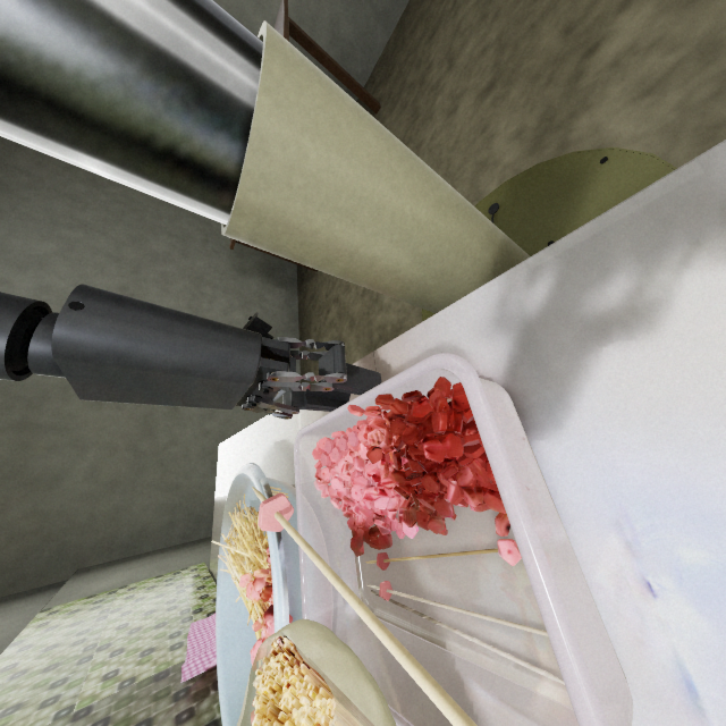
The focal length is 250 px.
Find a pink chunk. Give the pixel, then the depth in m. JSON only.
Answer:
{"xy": [286, 506], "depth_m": 0.120}

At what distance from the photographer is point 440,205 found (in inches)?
10.79

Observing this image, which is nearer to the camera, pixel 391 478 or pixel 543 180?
pixel 391 478

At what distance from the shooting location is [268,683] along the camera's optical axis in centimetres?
15.7

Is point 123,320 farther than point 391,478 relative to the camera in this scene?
No

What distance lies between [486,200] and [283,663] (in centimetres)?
91.8

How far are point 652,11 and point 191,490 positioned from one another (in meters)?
2.880

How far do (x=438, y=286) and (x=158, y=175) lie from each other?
0.952 feet

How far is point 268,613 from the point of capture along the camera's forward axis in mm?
272

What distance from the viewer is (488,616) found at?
193 millimetres

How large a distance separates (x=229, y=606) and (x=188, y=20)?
0.732m

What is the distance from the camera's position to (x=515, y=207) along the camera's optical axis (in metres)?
0.628

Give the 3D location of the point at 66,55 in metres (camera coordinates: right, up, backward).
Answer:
(-0.154, 0.160, -0.132)

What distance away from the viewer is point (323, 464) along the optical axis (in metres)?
0.317

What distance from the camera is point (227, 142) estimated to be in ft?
0.577

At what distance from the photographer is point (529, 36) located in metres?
1.024

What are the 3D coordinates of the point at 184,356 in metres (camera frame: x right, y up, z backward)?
(-0.104, 0.004, -0.148)

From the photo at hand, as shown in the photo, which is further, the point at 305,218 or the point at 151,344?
the point at 305,218
